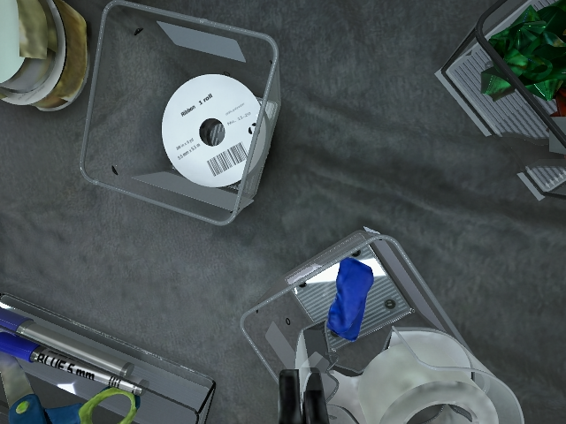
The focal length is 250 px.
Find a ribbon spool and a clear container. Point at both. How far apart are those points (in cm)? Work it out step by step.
Ribbon spool: pixel (72, 31), depth ≈ 20.7 cm
Clear container: pixel (127, 60), depth ≈ 15.5 cm
Difference across the image ≈ 9.5 cm
Depth difference = 20.7 − 15.5 = 5.2 cm
Straight-line distance = √(difference across the image² + depth difference²) = √(9.5² + 5.2²) = 10.8 cm
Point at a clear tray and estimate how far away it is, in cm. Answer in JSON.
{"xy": [184, 395], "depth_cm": 22.2}
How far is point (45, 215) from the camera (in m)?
0.25
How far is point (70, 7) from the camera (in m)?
0.21
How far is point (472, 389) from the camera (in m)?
0.09
